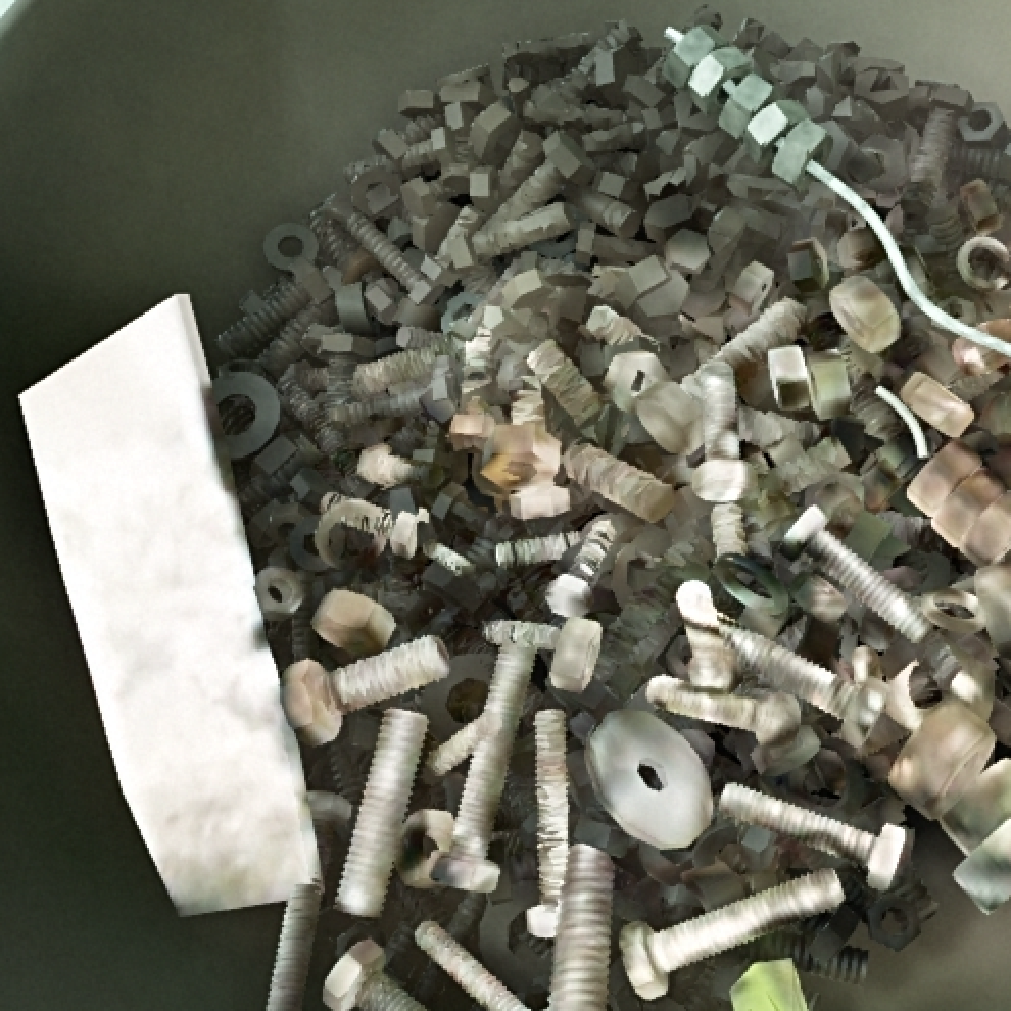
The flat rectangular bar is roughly 4 centimetres across.
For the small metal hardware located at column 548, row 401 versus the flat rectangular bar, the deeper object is the small metal hardware.
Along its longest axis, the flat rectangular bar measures 12 centimetres.
